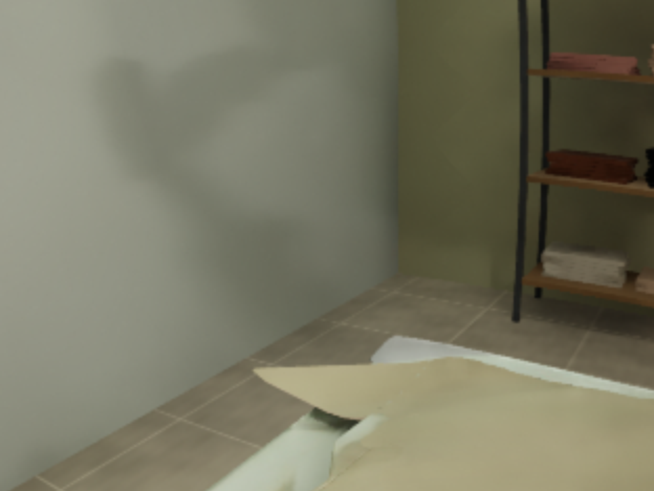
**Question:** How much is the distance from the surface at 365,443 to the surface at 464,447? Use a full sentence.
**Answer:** Measured in 3D, the distance from the surface at 365,443 to the surface at 464,447 is 42 mm.

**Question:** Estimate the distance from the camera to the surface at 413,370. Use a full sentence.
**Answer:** From the lens, the surface at 413,370 is about 317 mm away.

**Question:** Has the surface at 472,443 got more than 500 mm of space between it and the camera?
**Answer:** no

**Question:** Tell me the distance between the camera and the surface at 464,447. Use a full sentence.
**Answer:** By my estimate, the surface at 464,447 is 231 mm from the camera.

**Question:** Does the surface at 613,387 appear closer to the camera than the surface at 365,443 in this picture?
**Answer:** no

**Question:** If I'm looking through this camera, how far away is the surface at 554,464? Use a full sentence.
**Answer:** From the lens, the surface at 554,464 is about 218 mm away.

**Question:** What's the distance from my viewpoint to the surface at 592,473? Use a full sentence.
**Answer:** Looking through the camera, the surface at 592,473 is about 211 mm away.

